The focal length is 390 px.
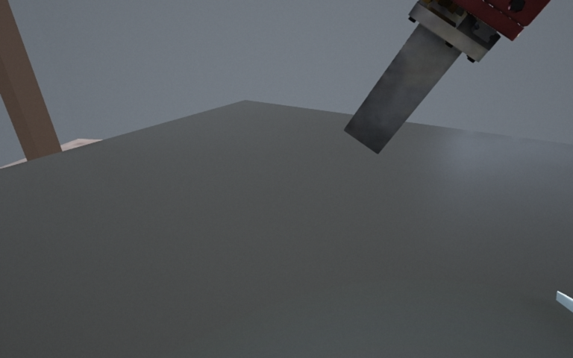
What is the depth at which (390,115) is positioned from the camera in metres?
0.21

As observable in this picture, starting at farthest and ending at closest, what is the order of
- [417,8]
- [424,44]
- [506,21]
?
[424,44]
[417,8]
[506,21]

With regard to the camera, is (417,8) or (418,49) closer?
(417,8)

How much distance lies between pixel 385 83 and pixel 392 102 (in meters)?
0.01

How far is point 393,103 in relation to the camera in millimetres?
211

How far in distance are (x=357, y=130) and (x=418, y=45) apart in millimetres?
56

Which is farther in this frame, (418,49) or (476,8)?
(418,49)

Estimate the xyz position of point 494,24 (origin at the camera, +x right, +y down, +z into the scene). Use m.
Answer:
(0.080, -0.059, 0.150)

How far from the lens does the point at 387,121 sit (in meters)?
0.22

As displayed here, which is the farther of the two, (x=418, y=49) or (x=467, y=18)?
(x=418, y=49)

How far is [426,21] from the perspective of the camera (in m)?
0.17

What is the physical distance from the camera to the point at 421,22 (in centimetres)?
17.2

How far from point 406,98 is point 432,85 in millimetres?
14

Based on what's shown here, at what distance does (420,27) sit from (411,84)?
2.8 cm

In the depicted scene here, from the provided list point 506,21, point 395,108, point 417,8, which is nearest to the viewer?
point 506,21

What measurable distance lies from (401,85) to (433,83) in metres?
0.02

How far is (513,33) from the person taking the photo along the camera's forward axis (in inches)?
5.87

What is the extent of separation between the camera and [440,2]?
0.22 m

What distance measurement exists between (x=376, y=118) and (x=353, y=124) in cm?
1.4

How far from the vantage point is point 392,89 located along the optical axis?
8.19 inches

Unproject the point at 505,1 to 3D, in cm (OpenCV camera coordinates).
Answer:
(8.2, -6.6, 14.6)

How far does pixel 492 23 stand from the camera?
15.0 cm

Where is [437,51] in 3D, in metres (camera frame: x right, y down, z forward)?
(0.074, -0.062, 0.192)
